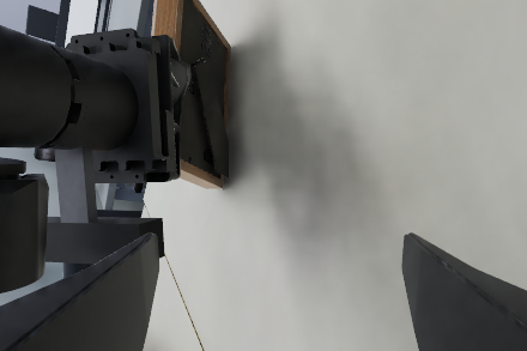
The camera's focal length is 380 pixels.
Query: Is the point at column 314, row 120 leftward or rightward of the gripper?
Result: That's right.
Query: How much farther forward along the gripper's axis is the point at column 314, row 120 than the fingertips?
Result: 19.4cm in the pointing direction.
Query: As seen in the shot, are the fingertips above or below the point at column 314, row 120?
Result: In the shot, the fingertips are below the point at column 314, row 120.
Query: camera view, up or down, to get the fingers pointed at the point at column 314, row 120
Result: The gripper should go up.
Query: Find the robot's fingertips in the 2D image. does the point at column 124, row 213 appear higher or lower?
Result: The point at column 124, row 213 is higher in the 2D image.
